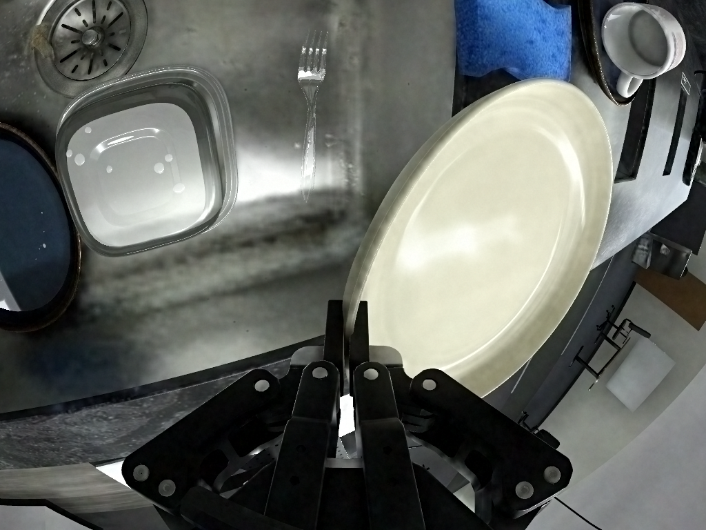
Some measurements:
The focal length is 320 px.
**Question:** How far away from the viewer does the sink drain strainer located at (92,40) sit (cm)? Round it.
**Answer:** 16cm

**Question:** What's the camera depth reading for the clear plastic container located at (170,144) (cm)? Round it.
**Answer:** 20cm

**Question:** Which has the larger distance to the camera, pixel (365,196) or pixel (446,191)?
**Answer:** pixel (365,196)

**Question:** Pick the nearer of pixel (265,190) and pixel (209,48).
**Answer:** pixel (209,48)

**Question:** From where this photo was taken, how far away is the fork located at (308,165) (cm)? Round it.
**Answer:** 31cm

**Question:** Estimate how far from the lens pixel (530,330) is. I need it in cm. Round it.
**Answer:** 24cm

**Question:** the depth at the white mug located at (628,36) (cm)? Round it.
**Answer:** 21cm

**Question:** Compute the depth of pixel (24,373) in camera coordinates. I need it in cm. Round it.
**Answer:** 19cm

